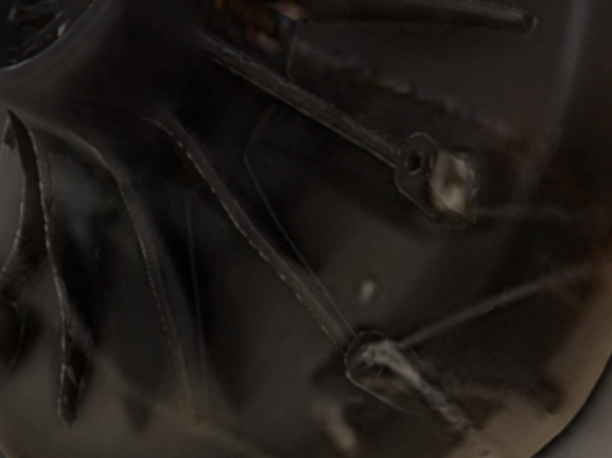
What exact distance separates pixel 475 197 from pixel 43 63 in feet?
0.170

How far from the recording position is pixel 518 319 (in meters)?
0.553

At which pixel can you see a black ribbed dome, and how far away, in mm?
[341,202], 561 mm

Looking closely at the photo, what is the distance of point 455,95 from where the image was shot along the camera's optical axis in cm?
56.1

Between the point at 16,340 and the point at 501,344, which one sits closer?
the point at 501,344

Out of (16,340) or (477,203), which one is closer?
(477,203)

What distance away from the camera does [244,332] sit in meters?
0.565

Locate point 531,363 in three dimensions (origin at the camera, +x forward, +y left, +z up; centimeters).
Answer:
(55.6, -2.6, -1.5)

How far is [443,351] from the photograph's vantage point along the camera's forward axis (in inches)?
21.71

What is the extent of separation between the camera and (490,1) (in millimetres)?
566

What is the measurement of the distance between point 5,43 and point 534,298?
74 mm

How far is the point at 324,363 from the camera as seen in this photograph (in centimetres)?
55.8

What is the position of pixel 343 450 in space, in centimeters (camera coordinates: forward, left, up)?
(55.8, -0.4, -2.5)

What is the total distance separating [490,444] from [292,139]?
43 mm

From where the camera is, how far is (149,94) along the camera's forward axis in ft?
1.846

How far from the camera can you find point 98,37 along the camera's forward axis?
55.8 centimetres

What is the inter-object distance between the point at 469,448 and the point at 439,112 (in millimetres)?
39
